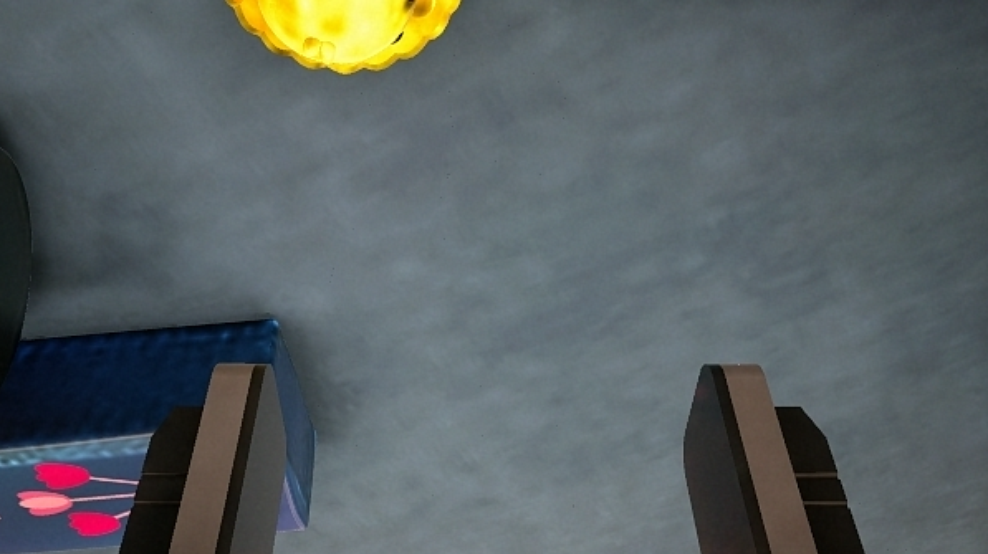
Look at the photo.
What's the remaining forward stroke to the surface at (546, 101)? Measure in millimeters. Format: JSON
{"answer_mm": 119}
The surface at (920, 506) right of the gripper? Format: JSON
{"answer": true}
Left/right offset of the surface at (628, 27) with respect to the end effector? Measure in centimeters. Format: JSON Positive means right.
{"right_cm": 3.4}
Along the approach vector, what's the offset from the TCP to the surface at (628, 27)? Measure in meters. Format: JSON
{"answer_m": 0.119}
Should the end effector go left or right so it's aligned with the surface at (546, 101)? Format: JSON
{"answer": "right"}
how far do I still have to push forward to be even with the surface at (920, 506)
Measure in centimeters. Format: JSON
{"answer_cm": 12.3}
